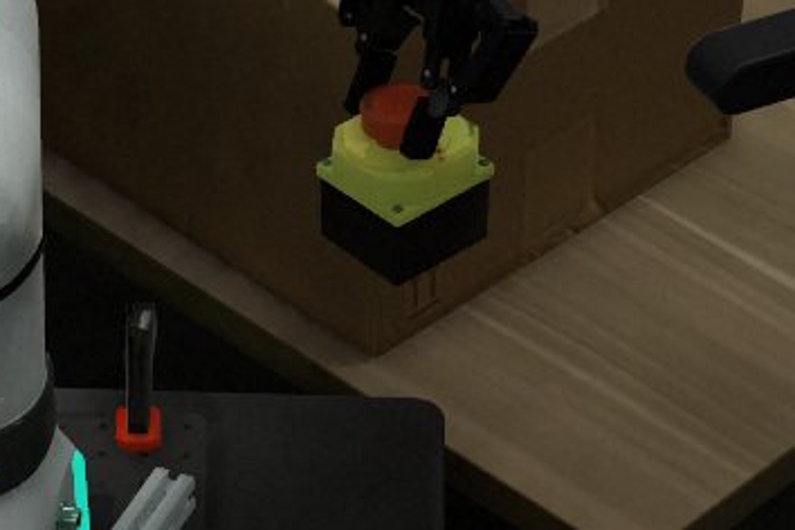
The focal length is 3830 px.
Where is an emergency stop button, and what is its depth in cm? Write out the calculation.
Pixel: (380, 232)
Edge pixels: (334, 134), (482, 240)
Span in pixels = sqrt((482 - 334)^2 + (240 - 134)^2) = 182 px
True span: about 10.6 cm
Distance = focal length * true span / span in pixels = 3830 * 10.6 / 182 = 223.1 cm
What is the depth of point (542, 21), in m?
2.451
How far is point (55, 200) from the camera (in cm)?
262.3
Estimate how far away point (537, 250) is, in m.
2.553
